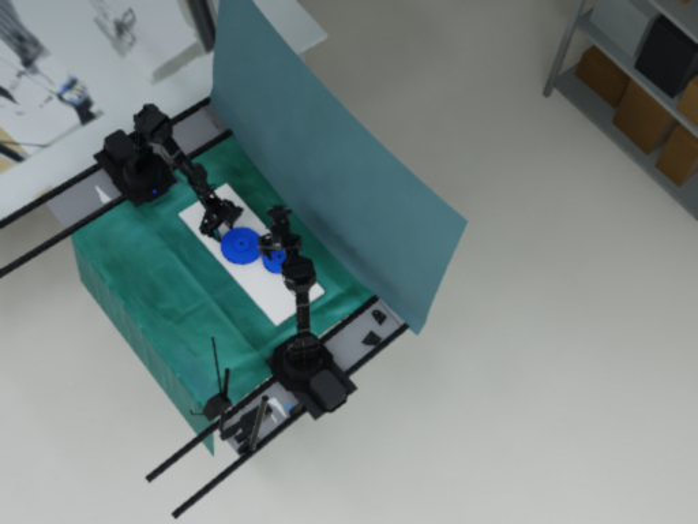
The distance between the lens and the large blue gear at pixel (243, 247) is 4.4 metres.
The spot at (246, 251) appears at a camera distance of 4.4 metres.
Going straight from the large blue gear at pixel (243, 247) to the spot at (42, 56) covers 1.2 metres.
